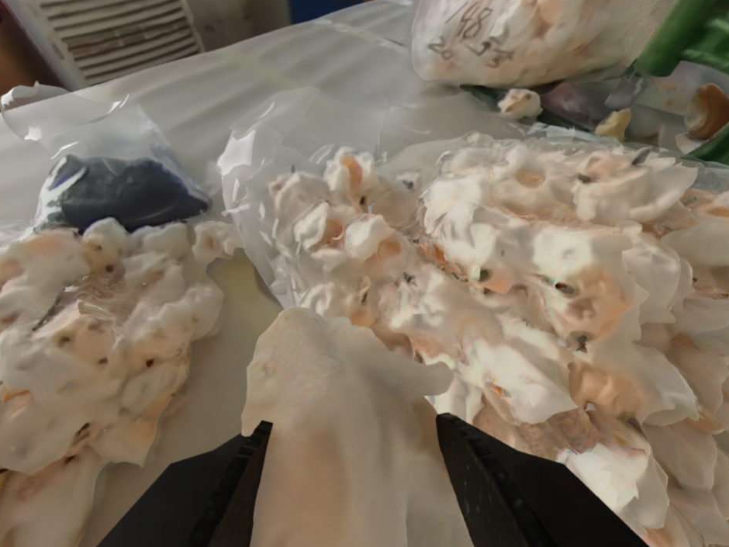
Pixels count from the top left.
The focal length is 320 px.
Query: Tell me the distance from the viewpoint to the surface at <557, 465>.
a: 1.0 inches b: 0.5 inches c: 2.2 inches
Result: c
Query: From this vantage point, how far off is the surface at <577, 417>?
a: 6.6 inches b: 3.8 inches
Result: a
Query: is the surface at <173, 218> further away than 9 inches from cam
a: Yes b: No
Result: a
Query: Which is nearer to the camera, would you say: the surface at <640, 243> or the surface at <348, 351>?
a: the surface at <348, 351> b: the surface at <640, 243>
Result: a
